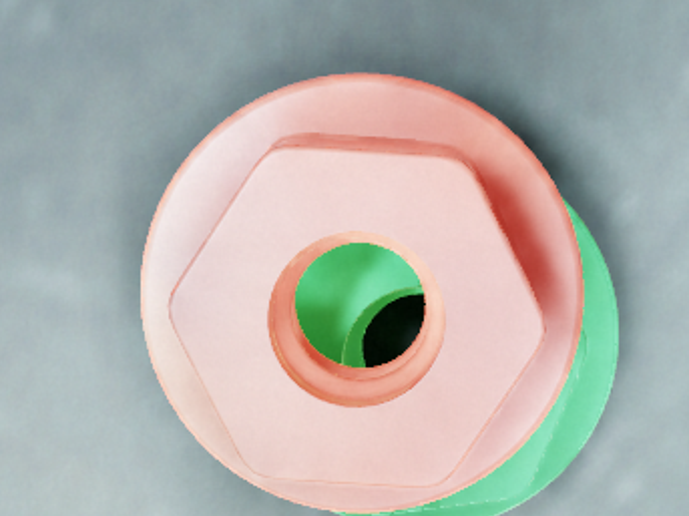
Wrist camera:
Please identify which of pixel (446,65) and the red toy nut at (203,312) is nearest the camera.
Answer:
the red toy nut at (203,312)
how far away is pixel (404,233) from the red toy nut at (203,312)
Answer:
15 mm
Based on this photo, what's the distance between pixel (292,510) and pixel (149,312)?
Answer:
28 mm
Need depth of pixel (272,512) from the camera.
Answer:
137 mm
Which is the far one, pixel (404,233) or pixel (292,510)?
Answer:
pixel (292,510)
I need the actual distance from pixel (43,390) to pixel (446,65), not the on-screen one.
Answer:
45 mm
